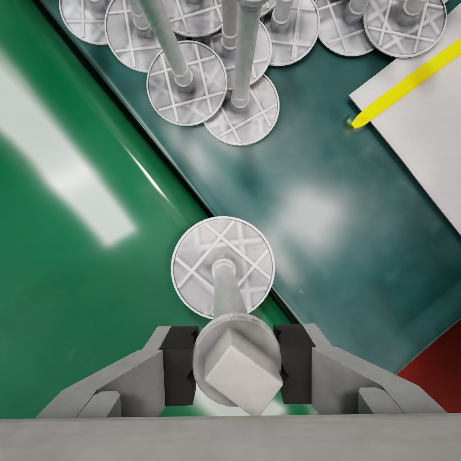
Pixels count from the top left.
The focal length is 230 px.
shift to point the gripper at the long yellow tape strip at pixel 422,76: right: 226 mm; up: 212 mm
axial distance tip to the long yellow tape strip at pixel 422,76: 205 mm
